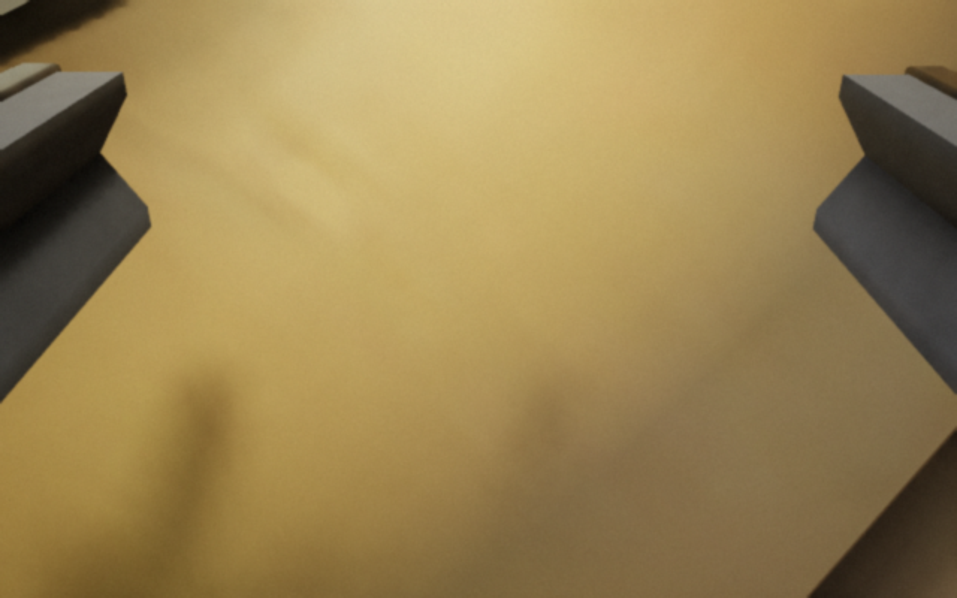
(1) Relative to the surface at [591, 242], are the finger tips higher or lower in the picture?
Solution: higher
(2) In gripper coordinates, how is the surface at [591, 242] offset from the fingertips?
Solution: right 3.5cm, down 7.8cm, forward 13.2cm
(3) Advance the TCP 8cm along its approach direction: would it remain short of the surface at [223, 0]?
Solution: yes
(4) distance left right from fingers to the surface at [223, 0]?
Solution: left 7.4cm
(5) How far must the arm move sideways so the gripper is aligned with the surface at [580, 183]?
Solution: right 3.1cm
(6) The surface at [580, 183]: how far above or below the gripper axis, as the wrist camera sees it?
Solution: down 6.0cm
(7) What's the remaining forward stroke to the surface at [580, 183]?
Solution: about 13.9cm
